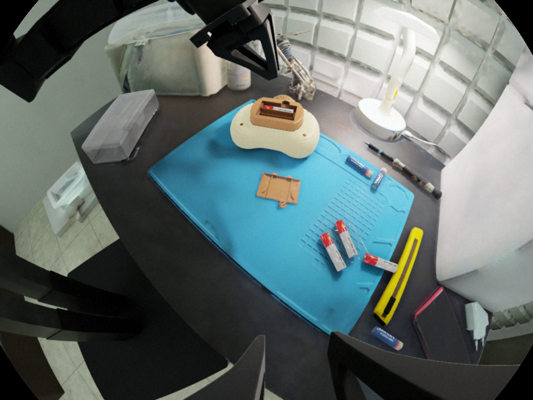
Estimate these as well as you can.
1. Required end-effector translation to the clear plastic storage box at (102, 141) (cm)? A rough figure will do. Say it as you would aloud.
Twenty-seven centimetres to the left, then fifteen centimetres up, then eighteen centimetres forward
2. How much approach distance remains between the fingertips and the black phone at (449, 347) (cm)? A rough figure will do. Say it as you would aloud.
Six centimetres
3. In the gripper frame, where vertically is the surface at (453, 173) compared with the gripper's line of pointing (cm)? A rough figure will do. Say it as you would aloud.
Ten centimetres up
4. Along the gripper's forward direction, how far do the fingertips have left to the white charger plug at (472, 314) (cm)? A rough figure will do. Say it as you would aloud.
Seven centimetres
